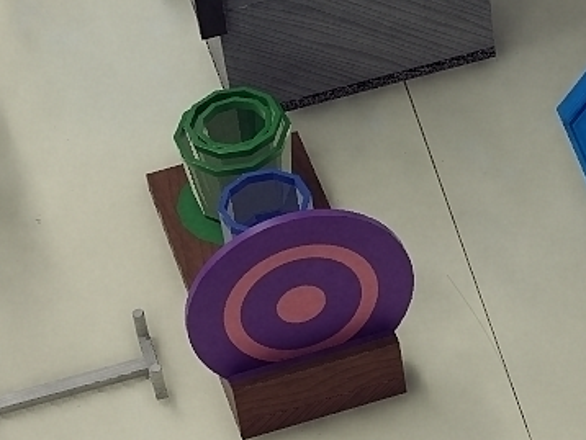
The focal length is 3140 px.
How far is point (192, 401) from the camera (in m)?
1.551
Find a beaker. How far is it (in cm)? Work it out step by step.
Pixel: (218, 159)
Opposite edges: (185, 132), (281, 120)
Size in the image = sqrt((281 - 185)^2 + (132 - 120)^2) = 97 px
True size ≈ 4.9 cm
Depth = focal length * true size / size in the image = 3140 * 4.9 / 97 = 158.6 cm
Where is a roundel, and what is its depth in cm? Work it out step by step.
Pixel: (231, 319)
Opposite edges: (185, 317), (407, 252)
Size in the image = sqrt((407 - 185)^2 + (317 - 252)^2) = 231 px
True size ≈ 11.0 cm
Depth = focal length * true size / size in the image = 3140 * 11.0 / 231 = 149.5 cm
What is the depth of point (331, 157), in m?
1.663
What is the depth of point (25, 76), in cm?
175.1
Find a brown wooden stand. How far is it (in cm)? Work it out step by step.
Pixel: (292, 385)
Opposite edges: (231, 408), (402, 360)
Size in the image = sqrt((402 - 231)^2 + (408 - 360)^2) = 178 px
True size ≈ 8.6 cm
Depth = focal length * true size / size in the image = 3140 * 8.6 / 178 = 151.7 cm
